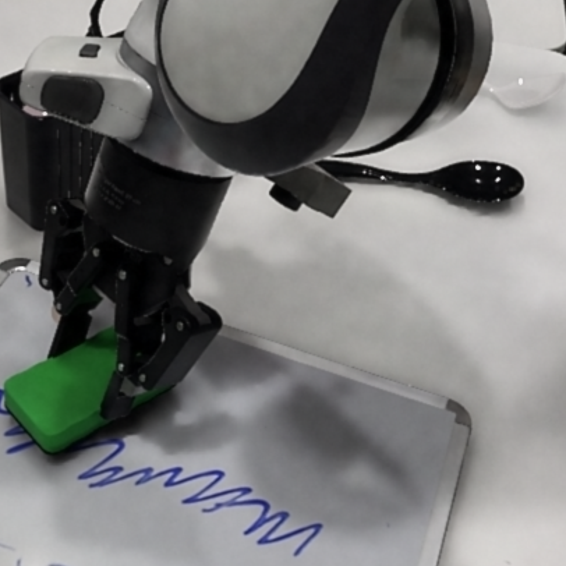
Input: Tell me the distance from the viewpoint to the green eraser @ (55, 407). [cm] No need to be exact.
Output: 60
Input: Tell me the distance from the viewpoint to the black spoon @ (496, 186). [cm] No need to be exact.
Output: 89
Input: Tell me the distance from the viewpoint to the clear spoon @ (536, 92). [cm] No need to be exact.
Output: 101
Input: Tell me the distance from the viewpoint to point (487, 255). [cm] No need to be exact.
Output: 83
